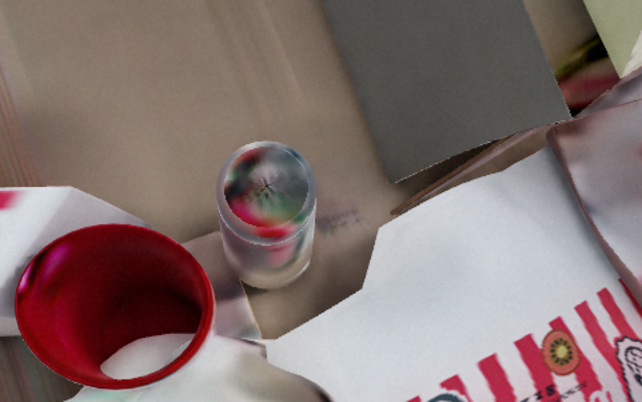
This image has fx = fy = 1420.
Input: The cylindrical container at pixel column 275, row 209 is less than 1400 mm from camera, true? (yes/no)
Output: yes
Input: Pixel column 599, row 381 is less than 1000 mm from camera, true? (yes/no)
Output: yes
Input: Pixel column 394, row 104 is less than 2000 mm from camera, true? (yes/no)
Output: yes
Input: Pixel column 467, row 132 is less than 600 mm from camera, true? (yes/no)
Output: no
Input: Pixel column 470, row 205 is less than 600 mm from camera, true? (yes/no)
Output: no
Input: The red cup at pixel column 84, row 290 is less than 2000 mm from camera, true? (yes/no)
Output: yes
